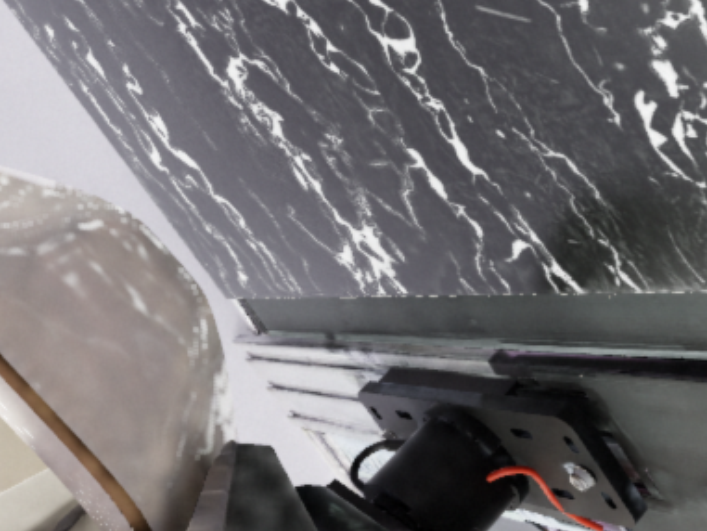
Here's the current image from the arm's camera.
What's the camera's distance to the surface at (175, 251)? Estimated at 84.4 centimeters.
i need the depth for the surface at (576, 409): 50.2 centimeters from the camera.
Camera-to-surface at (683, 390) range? 45.0 centimeters or so.
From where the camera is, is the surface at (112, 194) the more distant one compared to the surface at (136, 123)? yes
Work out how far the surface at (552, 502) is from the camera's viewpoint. Roughly 56.1 centimeters from the viewpoint.
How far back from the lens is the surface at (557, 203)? That's 43.1 centimeters.
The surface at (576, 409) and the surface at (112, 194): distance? roughly 44.6 centimeters
